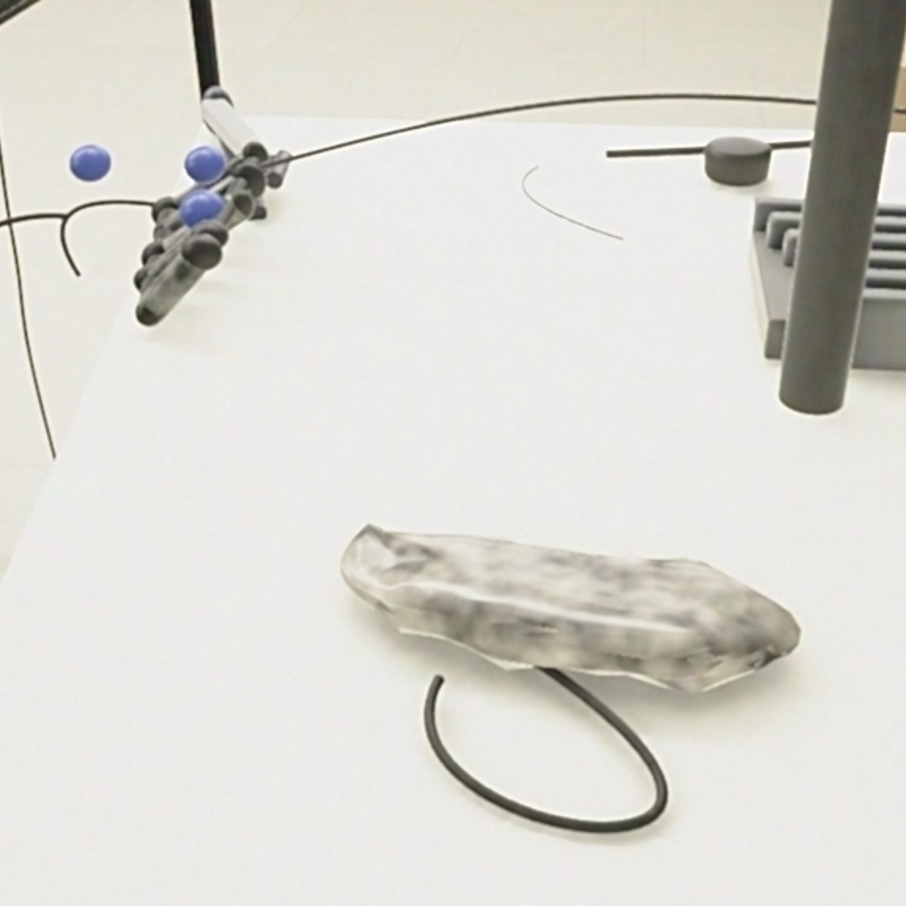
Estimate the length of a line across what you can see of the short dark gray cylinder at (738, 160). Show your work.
True size ≈ 3.9 cm
Edges: (703, 160), (772, 160)
Size in the image = 772 - 703 = 69 px
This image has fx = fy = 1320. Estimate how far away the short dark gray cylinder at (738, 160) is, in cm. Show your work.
Depth = focal length × true size / size in the image = 1320 × 3.9 / 69 = 74.6 cm
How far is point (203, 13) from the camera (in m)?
1.386
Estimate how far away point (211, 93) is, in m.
0.786
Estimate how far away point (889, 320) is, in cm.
55.7
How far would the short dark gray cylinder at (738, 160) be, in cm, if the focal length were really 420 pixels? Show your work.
Depth = focal length × true size / size in the image = 420 × 3.9 / 69 = 23.7 cm
